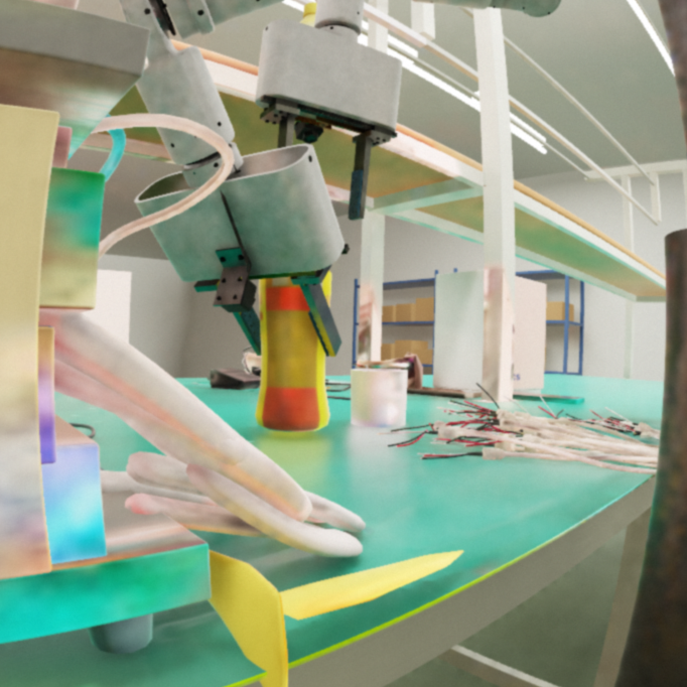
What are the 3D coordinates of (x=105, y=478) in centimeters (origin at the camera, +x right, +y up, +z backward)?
(-8.1, -4.4, -16.1)

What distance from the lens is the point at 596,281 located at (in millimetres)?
2018

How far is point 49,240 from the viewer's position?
9.8cm

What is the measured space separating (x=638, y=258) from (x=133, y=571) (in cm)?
184.6

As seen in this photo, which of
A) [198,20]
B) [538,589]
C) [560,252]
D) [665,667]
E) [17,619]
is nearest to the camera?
[17,619]

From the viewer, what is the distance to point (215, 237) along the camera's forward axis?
40.5 cm

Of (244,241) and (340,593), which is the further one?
(244,241)

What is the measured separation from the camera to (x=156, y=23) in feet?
0.951

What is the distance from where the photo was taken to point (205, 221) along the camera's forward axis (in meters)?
0.395

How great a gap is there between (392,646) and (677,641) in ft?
0.312

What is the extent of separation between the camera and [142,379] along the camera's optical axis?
117mm

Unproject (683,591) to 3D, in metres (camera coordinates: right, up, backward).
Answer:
(0.101, -0.071, -0.121)

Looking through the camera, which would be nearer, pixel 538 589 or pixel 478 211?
pixel 538 589

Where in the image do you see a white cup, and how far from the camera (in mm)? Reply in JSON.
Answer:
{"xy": [371, 385], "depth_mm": 556}

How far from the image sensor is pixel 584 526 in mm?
264

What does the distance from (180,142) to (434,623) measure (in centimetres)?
33.6

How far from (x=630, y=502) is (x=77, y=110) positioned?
1.253 ft

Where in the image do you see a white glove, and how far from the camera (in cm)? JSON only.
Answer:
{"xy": [252, 498], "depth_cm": 15.3}

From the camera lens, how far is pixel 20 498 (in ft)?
0.298
